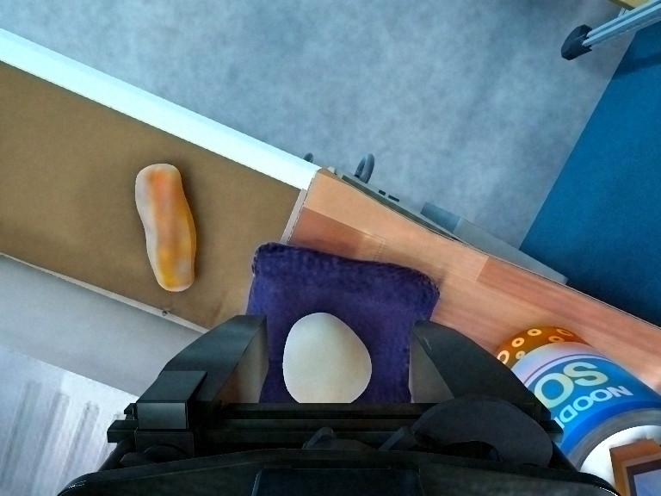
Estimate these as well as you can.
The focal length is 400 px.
<question>Estimate the distance from the camera to the surface at (607,180).</question>
<answer>60.4 centimeters.</answer>
<question>In terms of depth, which comes first from the camera: the surface at (34,124) or the surface at (346,461)?</question>
<answer>The surface at (346,461).</answer>
<question>Tell me how far it is between the surface at (346,461) and the surface at (34,124).</question>
<answer>35.2 centimeters.</answer>
<question>Estimate depth: the surface at (97,492).</question>
<answer>7.0 centimeters.</answer>
<question>does the surface at (261,238) sit further than 10 centimeters away from the lens</question>
<answer>Yes.</answer>
<question>Distance of the surface at (647,74) from camera < 100 centimeters?</question>
<answer>Yes.</answer>
